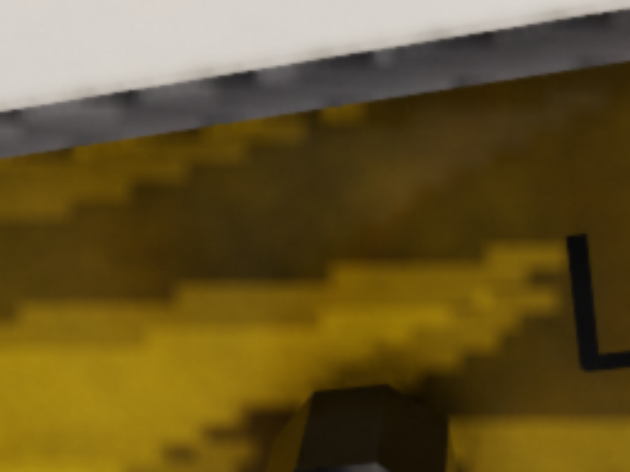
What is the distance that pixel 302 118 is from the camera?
0.398 ft

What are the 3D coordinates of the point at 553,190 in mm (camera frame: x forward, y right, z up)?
(121, 26, 5)

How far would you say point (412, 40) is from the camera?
6.9 cm

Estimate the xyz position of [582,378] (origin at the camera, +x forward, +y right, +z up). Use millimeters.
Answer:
(131, 31, -17)

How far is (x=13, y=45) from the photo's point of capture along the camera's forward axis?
7.2 cm

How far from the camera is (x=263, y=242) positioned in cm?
12.8

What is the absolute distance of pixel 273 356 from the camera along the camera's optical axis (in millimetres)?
135

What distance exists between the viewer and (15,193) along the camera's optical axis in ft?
0.43

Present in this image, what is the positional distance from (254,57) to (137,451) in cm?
8.6

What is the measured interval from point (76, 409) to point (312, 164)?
0.153 ft

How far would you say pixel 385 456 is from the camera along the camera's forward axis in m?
0.12

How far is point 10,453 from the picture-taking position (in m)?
0.15

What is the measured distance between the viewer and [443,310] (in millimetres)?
129

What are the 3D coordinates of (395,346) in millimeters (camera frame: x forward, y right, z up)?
(132, 9, -13)
